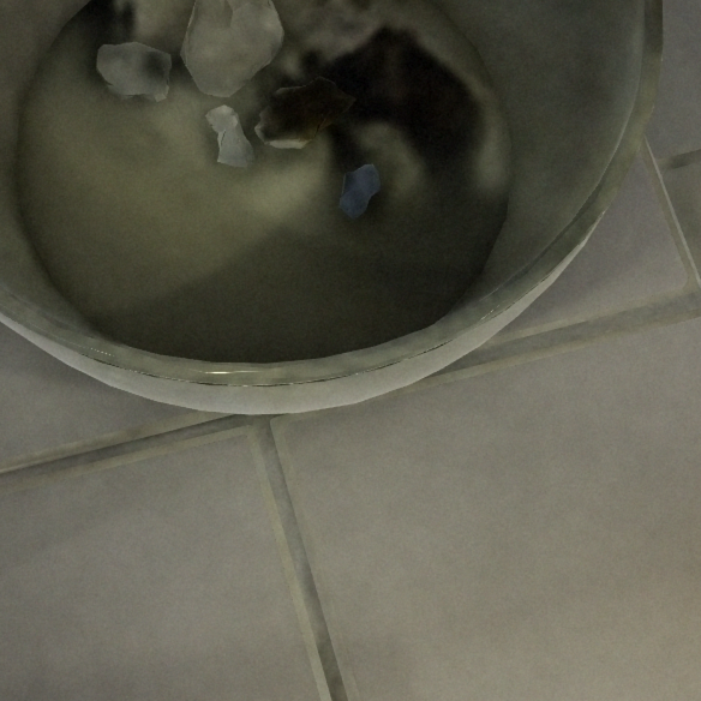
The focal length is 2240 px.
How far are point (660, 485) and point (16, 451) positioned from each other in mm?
125

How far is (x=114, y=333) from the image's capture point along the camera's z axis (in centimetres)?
43.1

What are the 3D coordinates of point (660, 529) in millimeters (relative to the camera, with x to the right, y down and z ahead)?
(59, 34, 429)

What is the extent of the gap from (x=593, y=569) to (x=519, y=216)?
70mm

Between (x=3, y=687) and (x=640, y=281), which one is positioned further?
(x=640, y=281)

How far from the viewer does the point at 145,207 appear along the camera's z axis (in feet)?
1.451

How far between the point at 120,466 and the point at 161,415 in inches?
0.51

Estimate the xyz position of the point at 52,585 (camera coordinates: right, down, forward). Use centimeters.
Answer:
(-5.7, 4.5, 42.6)

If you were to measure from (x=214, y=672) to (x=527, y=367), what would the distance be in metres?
0.086

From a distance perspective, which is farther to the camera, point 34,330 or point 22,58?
point 22,58

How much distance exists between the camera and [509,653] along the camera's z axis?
16.52 inches

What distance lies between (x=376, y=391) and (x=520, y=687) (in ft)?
0.221

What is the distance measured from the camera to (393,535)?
16.90 inches

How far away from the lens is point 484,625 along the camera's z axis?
422 millimetres

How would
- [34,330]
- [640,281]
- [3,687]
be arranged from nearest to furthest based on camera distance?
[34,330], [3,687], [640,281]

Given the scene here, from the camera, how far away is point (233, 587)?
1.397 feet

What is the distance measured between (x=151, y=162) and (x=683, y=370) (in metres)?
0.113

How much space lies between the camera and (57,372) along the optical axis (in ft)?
1.457

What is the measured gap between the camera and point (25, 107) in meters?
0.451

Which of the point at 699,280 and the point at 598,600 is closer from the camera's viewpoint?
the point at 598,600

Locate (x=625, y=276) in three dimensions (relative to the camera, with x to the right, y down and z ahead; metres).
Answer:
(0.055, -0.015, 0.451)

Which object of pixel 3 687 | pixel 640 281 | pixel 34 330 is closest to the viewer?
pixel 34 330

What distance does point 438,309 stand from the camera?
43.3 cm
